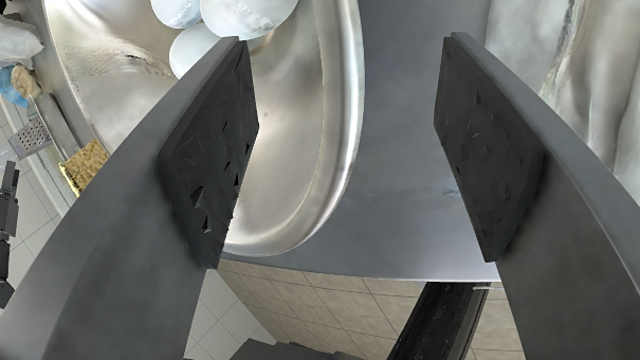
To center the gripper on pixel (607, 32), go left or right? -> Right.
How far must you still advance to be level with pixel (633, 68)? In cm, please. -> 2.0 cm.
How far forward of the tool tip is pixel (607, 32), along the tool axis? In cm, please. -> 3.3 cm.
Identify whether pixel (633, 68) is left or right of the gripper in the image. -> Right.
